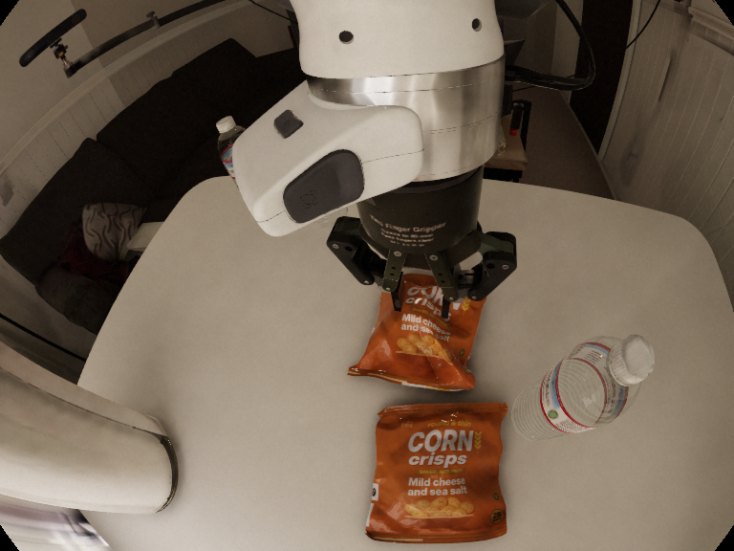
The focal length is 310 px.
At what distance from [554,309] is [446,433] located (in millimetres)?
216

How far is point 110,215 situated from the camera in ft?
3.42

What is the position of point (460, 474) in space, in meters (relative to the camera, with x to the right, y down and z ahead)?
(0.088, 0.189, 0.238)

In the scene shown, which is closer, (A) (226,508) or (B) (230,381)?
(A) (226,508)

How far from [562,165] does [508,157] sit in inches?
55.49

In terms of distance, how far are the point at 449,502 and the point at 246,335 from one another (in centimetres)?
33.1

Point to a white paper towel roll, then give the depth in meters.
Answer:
(90, 433), 0.194 meters

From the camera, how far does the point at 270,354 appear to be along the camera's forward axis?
14.97 inches

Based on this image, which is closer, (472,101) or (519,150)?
(472,101)

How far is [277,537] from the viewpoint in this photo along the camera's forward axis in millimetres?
244

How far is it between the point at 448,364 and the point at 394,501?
152mm

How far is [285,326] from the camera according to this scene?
0.40 meters

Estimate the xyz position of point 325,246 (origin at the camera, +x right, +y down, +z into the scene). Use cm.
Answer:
(-6.4, -4.5, 47.0)

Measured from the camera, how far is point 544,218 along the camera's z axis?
429 millimetres

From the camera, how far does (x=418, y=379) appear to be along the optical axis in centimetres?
31.3

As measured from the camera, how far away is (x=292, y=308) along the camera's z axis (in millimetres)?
415

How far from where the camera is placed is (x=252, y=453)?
0.31m

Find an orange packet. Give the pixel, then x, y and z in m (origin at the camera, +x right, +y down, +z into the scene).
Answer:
[453,481], at (0.081, 0.192, 0.232)

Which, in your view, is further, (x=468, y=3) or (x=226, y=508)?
(x=226, y=508)
